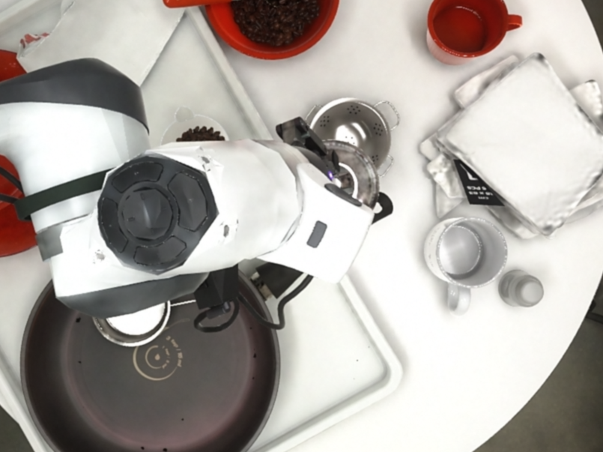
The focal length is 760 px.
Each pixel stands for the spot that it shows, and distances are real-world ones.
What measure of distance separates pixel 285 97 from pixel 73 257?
515 millimetres

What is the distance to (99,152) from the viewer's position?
50.8 centimetres

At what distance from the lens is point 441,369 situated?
0.959 m

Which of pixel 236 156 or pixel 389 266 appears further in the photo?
pixel 389 266

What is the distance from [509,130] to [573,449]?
1050 mm

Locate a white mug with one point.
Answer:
(466, 239)

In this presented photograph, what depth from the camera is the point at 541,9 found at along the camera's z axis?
0.960m

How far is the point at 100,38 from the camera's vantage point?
0.931m

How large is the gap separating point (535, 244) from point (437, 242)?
170mm

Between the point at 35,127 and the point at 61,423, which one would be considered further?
the point at 61,423

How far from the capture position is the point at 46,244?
1.696 feet

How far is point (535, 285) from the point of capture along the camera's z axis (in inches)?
34.96

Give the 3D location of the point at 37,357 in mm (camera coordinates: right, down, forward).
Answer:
(-323, 162, 928)

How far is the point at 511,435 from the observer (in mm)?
1670

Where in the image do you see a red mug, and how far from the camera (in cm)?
(452, 21), 95.9 cm

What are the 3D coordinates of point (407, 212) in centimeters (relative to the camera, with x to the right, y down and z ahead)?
(13.4, -1.7, 96.0)

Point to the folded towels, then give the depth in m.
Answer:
(519, 154), 0.888 m

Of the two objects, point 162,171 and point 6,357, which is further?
point 6,357

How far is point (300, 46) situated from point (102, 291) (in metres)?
0.495

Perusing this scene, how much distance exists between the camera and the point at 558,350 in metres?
0.958
